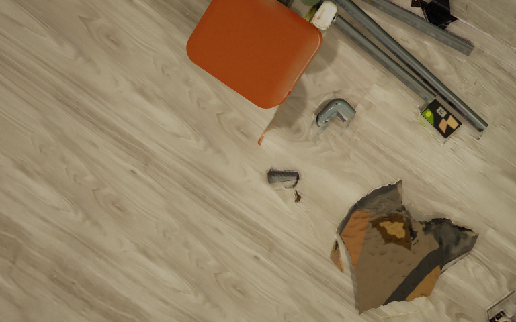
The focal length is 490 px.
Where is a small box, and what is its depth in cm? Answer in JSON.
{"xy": [438, 112], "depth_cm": 122.4}
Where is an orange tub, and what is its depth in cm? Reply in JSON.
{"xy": [252, 62], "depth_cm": 96.1}
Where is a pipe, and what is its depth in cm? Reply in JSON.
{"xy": [379, 53], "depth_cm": 119.7}
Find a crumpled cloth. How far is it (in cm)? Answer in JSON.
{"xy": [401, 270], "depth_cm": 128.1}
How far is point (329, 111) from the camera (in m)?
1.23
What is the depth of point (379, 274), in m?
1.29
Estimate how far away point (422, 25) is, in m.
1.17
